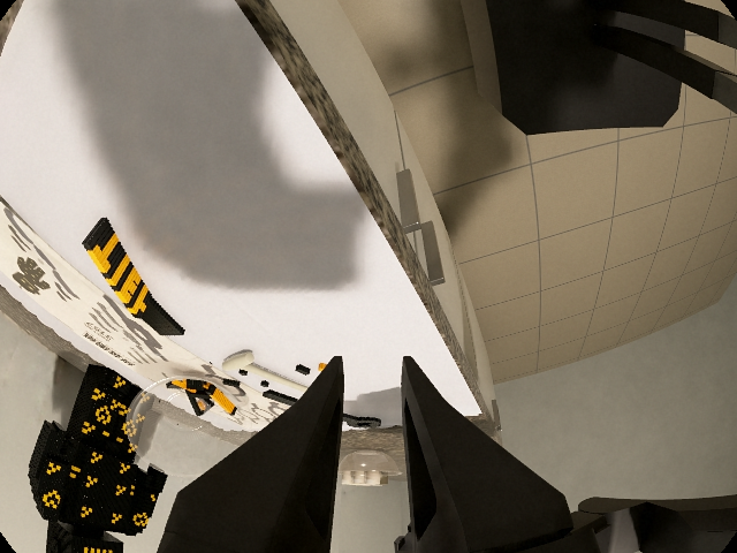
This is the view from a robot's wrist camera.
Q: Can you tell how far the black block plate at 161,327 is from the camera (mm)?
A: That's 224 millimetres.
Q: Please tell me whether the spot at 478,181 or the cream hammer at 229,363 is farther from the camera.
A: The spot at 478,181, it's more distant.
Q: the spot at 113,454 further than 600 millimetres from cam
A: No.
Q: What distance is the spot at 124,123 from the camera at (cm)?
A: Close to 9.9 centimetres.
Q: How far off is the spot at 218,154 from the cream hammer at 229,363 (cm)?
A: That's roughly 20.3 centimetres.
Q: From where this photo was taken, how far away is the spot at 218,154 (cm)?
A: I'd estimate 11.8 centimetres.
